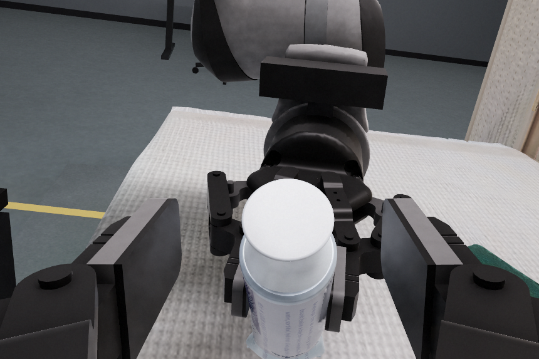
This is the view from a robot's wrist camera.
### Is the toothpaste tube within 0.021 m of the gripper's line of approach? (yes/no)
no

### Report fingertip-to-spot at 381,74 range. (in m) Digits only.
0.210

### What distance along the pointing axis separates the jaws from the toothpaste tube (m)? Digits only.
0.035

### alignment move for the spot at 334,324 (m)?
0.022 right and 0.073 down

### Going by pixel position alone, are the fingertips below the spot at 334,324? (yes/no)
no

